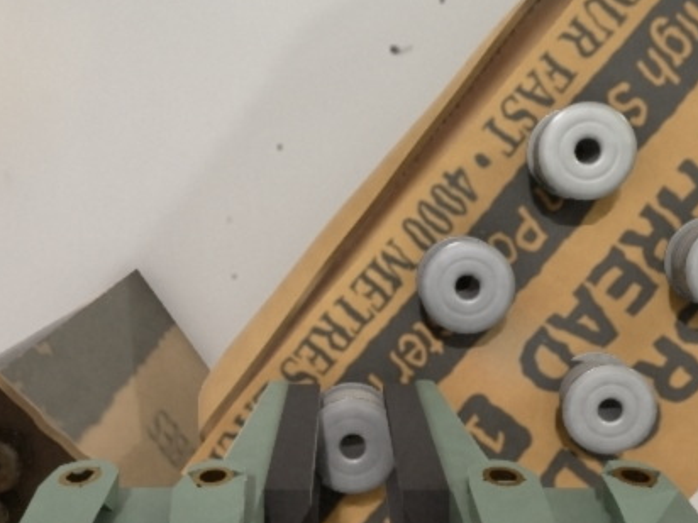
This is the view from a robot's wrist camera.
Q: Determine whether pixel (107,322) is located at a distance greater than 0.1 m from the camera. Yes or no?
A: yes
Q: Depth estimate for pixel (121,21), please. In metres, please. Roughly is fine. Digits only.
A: 0.24
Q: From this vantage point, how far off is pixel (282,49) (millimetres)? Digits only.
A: 244
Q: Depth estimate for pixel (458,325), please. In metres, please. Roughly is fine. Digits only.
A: 0.15
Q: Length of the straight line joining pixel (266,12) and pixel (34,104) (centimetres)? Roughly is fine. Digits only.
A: 10
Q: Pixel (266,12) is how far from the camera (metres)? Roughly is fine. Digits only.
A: 0.24
